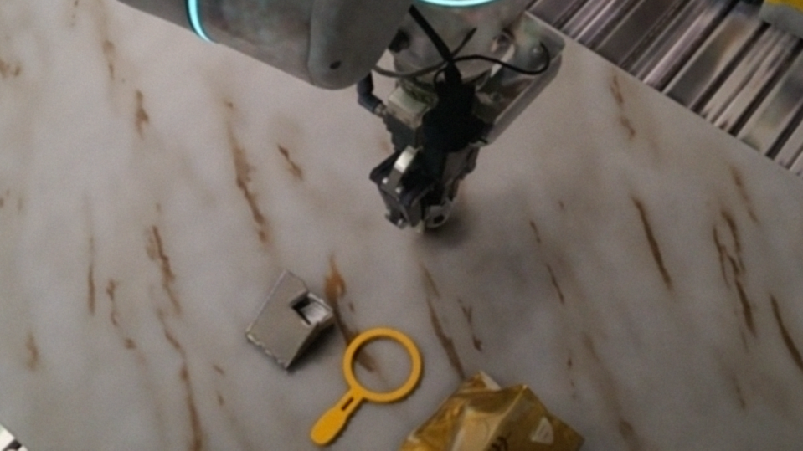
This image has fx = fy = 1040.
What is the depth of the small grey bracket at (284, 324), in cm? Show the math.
Actual span ≈ 6.0 cm
Opposite edges: (263, 350), (311, 293)
Apparent span = √((311 − 263)² + (350 − 293)²) = 75 px
Distance = focal length × actual span / apparent span = 1040 × 6.0 / 75 = 83.2 cm
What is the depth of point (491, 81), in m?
0.623
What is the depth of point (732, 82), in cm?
101.7
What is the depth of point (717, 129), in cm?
98.4
